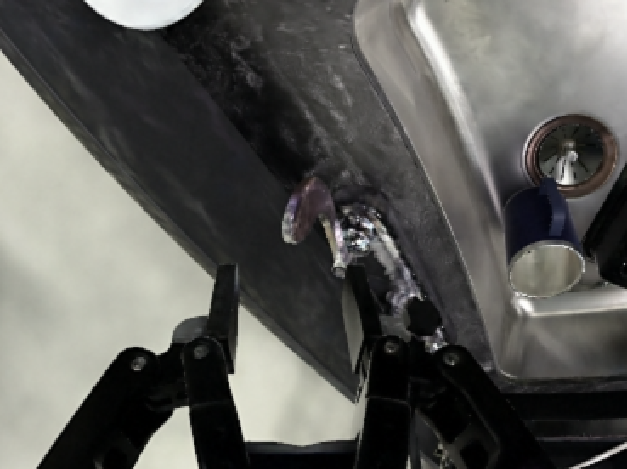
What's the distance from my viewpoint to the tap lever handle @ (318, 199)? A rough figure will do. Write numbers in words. Twenty centimetres.
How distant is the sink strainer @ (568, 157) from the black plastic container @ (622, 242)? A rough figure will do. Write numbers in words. Twelve centimetres.
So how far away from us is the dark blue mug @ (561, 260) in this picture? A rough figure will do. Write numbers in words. Thirty-seven centimetres.
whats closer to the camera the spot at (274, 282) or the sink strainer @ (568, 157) The spot at (274, 282).
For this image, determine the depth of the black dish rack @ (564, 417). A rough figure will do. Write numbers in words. Thirty-nine centimetres.
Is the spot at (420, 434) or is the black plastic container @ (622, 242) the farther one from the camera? The spot at (420, 434).
